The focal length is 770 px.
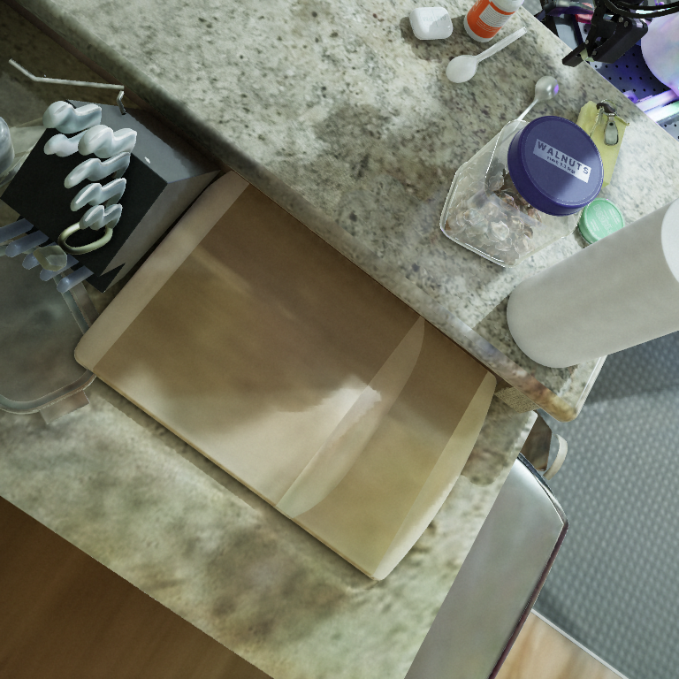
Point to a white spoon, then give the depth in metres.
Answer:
(460, 69), 1.057 metres

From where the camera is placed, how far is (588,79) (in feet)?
3.78

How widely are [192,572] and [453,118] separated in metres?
0.68

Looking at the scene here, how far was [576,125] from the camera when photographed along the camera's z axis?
88.8cm

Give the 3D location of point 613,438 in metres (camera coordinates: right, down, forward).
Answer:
(0.779, 0.281, 2.188)

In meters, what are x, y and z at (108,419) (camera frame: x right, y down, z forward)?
(-0.274, 0.095, 0.911)

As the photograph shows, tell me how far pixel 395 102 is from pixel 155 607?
1.21 meters

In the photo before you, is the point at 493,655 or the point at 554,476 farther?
the point at 554,476

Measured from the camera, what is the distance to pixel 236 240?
1004mm

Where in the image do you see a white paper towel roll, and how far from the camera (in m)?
(633,266), 0.780 m

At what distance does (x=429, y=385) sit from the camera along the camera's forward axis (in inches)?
41.29

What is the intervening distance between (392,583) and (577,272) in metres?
0.45

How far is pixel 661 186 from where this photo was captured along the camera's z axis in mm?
1150

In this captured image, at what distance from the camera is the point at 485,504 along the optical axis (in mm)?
1052

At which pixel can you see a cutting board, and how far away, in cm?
[337, 392], 100.1 cm

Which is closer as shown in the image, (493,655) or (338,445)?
(338,445)

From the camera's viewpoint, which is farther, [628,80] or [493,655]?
[628,80]

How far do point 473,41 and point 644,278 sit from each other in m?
0.50

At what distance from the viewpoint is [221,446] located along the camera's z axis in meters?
0.93

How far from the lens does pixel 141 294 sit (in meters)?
0.94
